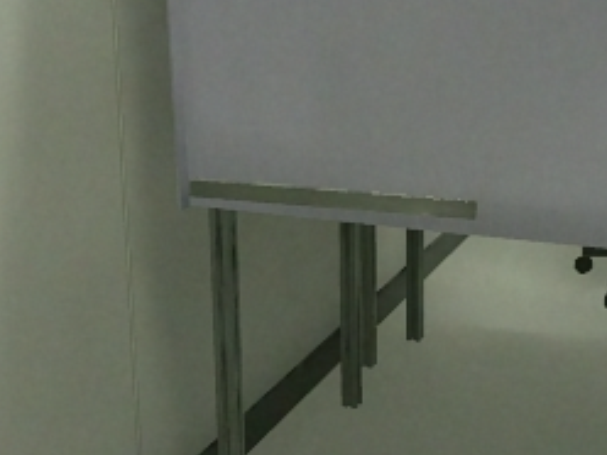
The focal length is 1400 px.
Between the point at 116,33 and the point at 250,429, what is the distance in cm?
107.6

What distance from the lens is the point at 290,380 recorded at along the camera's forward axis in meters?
3.376

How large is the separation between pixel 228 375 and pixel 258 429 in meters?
0.584

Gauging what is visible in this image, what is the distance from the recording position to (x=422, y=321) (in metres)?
3.852

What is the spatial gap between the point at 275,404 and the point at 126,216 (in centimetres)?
88.9

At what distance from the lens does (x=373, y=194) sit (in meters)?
2.373

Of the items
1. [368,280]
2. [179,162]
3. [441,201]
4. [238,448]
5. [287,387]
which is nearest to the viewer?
[441,201]

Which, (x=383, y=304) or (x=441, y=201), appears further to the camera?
(x=383, y=304)

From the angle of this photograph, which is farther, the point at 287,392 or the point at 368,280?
the point at 368,280

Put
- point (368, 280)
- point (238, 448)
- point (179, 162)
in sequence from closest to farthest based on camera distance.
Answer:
point (179, 162), point (238, 448), point (368, 280)

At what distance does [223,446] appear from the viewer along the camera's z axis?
2706mm

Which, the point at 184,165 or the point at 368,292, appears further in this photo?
the point at 368,292

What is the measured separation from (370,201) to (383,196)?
0.025m

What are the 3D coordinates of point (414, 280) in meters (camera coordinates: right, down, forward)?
(0.302, 0.143, 3.803)

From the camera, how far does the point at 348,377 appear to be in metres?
3.400

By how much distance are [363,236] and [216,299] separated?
101.1cm

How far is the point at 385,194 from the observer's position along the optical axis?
7.763 feet

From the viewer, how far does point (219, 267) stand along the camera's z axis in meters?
2.620

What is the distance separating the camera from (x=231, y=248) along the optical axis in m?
2.599

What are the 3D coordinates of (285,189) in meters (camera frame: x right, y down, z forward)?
(-0.032, -0.066, 2.438)

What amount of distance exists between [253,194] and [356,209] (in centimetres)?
19.4

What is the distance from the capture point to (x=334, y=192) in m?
2.402

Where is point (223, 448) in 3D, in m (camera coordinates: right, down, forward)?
(-0.152, 0.425, 2.707)
